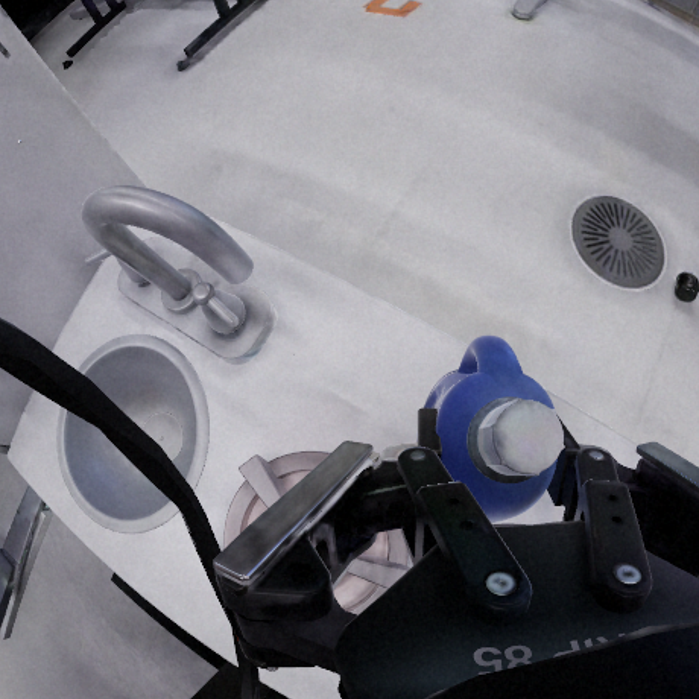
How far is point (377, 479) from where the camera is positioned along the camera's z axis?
0.118m

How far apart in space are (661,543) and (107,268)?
1.461ft

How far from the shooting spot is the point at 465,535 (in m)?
0.078

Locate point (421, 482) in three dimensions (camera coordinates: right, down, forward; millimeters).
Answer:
(18, 34, 106)

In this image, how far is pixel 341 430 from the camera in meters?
0.299

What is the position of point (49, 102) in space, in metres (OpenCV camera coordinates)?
(-0.226, -0.186, 0.235)

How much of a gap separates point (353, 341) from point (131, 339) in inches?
7.53

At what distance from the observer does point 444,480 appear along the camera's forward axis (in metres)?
0.106

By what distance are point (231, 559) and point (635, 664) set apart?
0.229ft

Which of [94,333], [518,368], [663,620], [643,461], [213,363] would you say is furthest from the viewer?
[94,333]

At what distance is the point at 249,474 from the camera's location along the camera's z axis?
0.275 m

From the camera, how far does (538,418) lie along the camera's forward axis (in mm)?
101

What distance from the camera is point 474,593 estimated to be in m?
0.064

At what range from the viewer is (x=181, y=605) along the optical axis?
0.279 meters

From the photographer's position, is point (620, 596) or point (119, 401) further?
point (119, 401)

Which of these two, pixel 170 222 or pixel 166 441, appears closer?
pixel 170 222

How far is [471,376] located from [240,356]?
0.686ft
